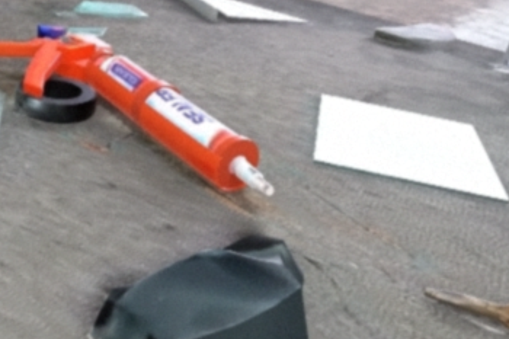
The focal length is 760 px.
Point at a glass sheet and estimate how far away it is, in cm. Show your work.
Location: (341, 133)
Edge pixels: (317, 128), (492, 165)
Size in the image = sqrt((492 - 317)^2 + (165 - 128)^2) = 179 px
Real size: about 20.1 cm
Distance from the camera = focal length * real size / size in the image = 760 * 20.1 / 179 = 85.3 cm
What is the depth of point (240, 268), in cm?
50.1
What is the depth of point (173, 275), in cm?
49.9
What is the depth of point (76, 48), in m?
0.840
